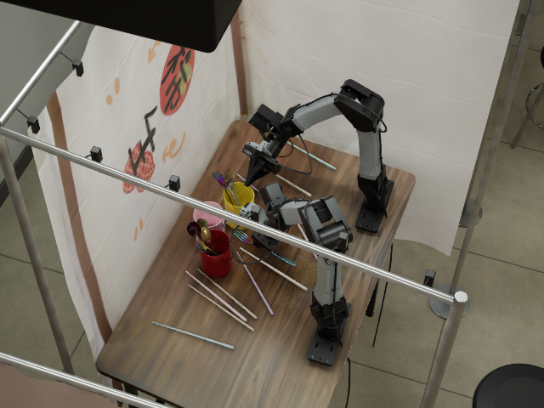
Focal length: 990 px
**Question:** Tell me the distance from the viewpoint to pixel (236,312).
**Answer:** ~2.69 metres

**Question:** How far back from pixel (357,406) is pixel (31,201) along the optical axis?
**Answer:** ~0.53 metres

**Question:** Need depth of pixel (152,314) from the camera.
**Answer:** ~2.69 metres

